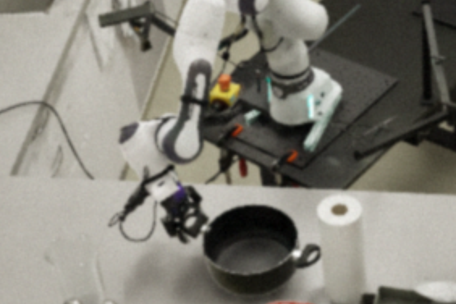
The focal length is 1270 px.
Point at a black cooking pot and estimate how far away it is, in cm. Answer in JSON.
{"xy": [251, 264], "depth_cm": 328.7}
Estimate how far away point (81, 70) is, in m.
4.393
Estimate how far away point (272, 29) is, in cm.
343.7
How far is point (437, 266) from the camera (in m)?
3.166
